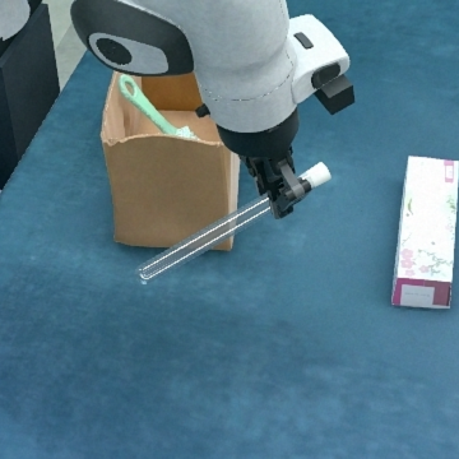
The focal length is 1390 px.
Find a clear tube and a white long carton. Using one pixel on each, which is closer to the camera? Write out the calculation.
Clear tube: pixel (149, 267), depth ~ 132.5 cm
White long carton: pixel (431, 239), depth ~ 150.4 cm
Compare the depths: 132.5 < 150.4
Closer: clear tube
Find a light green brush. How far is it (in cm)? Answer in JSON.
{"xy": [162, 126], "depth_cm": 154.9}
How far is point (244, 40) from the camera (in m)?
1.107
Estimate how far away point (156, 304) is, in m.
1.480
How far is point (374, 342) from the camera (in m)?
1.455
